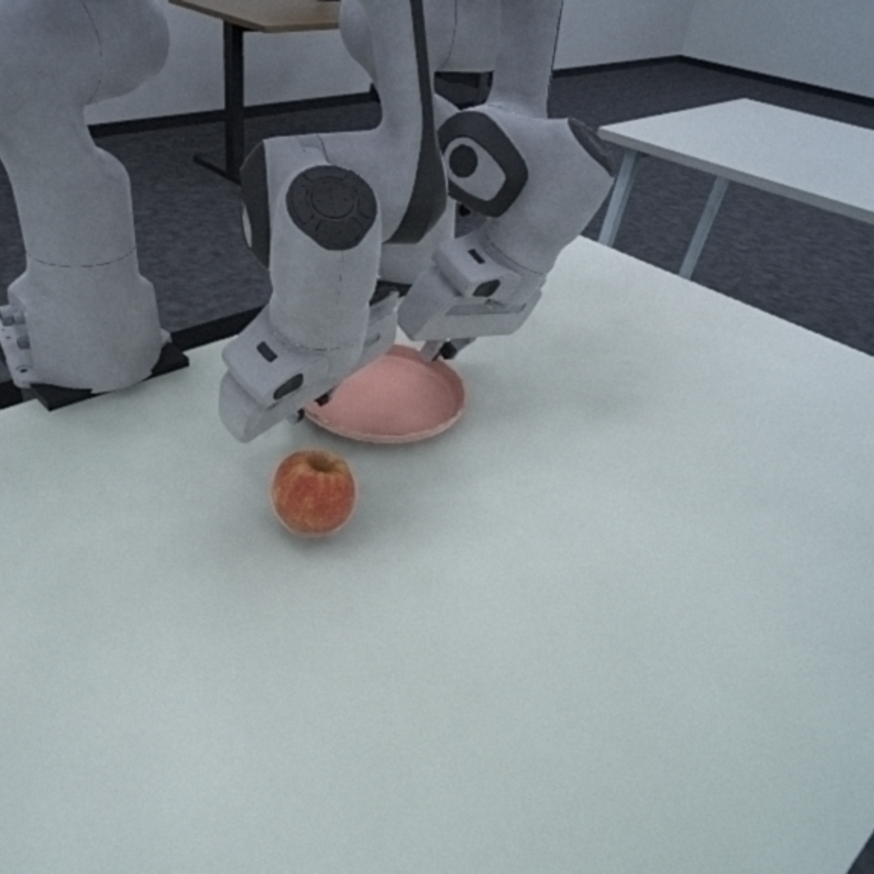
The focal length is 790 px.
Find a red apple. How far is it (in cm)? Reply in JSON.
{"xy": [328, 487], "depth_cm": 66.6}
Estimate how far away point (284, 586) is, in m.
0.657
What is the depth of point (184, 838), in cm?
48.3
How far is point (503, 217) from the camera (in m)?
0.802
